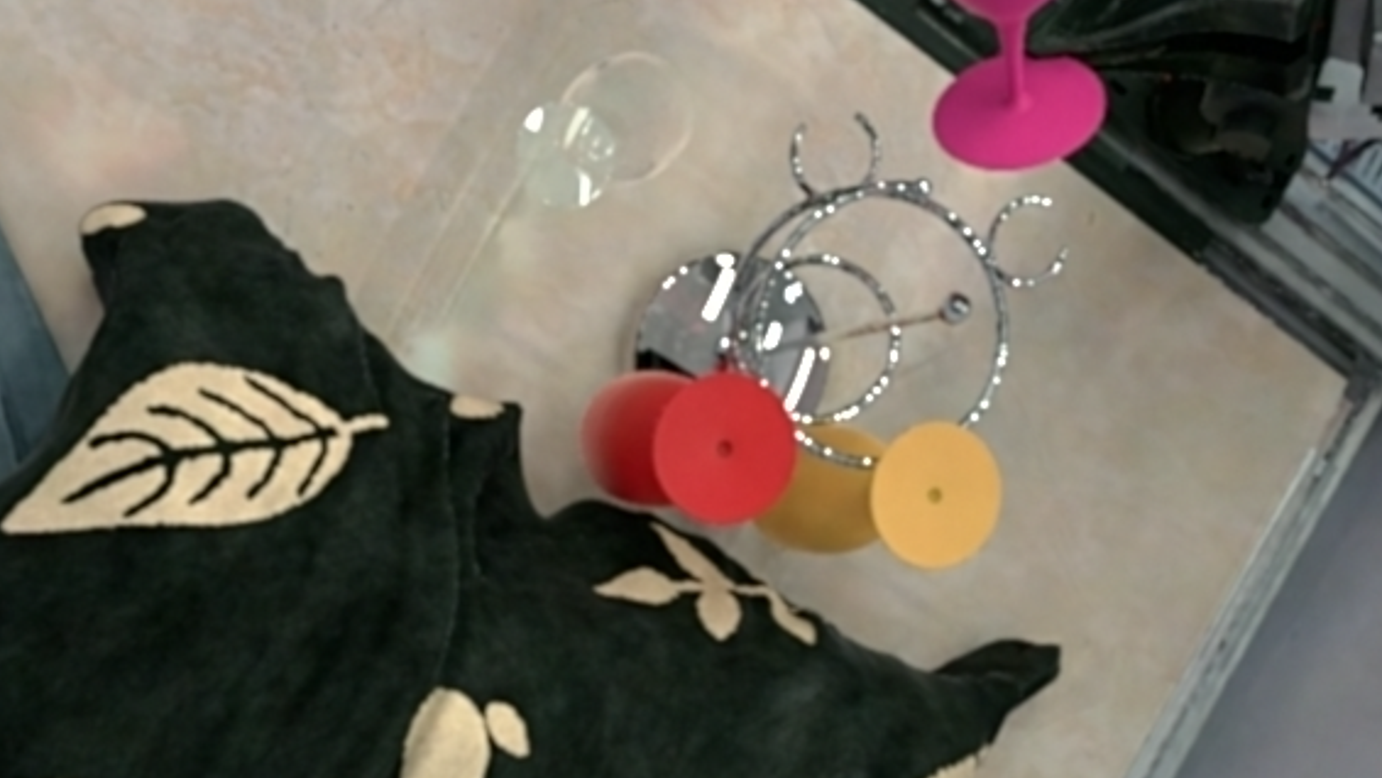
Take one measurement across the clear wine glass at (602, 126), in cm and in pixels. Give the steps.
Physical span ≈ 6.8 cm
Opposite edges: (577, 76), (632, 185)
Span in the image = √((632 - 577)² + (185 - 76)²) = 122 px
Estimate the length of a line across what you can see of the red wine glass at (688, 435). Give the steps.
Physical span ≈ 7.0 cm
Opposite edges: (688, 379), (688, 516)
Span in the image = 516 - 379 = 137 px
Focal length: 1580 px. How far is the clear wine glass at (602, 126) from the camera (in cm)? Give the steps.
Depth = focal length · physical span / span in the image = 1580 · 6.8 / 122 = 88.1 cm
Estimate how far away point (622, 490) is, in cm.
93.3
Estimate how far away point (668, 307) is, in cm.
103.7
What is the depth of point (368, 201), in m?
1.001
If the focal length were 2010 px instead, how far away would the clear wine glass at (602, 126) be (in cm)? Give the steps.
Depth = focal length · physical span / span in the image = 2010 · 6.8 / 122 = 112.0 cm
